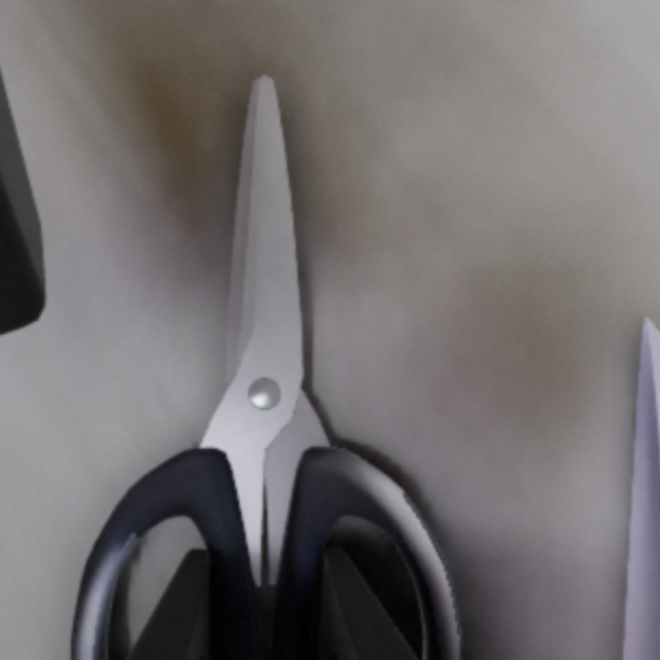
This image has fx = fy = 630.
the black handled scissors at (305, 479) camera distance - 0.108 metres
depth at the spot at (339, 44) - 0.141 metres
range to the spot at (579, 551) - 0.121 metres
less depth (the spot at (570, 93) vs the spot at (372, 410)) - The spot at (372, 410)
